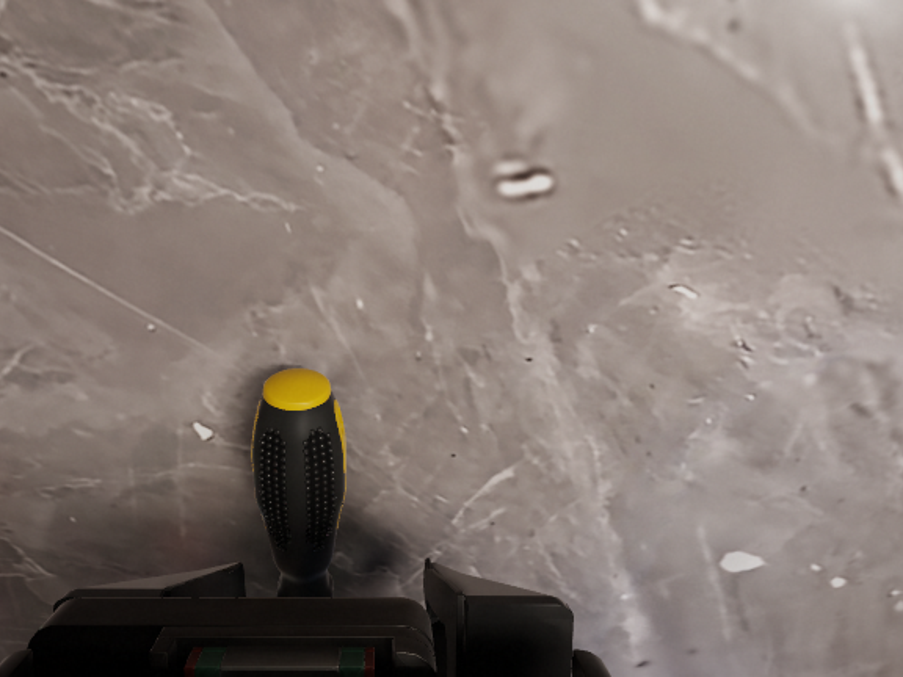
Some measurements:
How much should the claw move across and up or down to aim at the point at (831,414)? Use centimetres. Positive means right and up. -> (+14.7, +5.0)
Is the point at (43,463) sitting left or right of the fingertips? -> left
From the hand camera, give the point at (43,463)'s vertical offset from the gripper centerline. Use centimetres. Count up as positive. -> +3.6
What's the camera's distance to the point at (831,414)? Use centimetres. -> 21.1
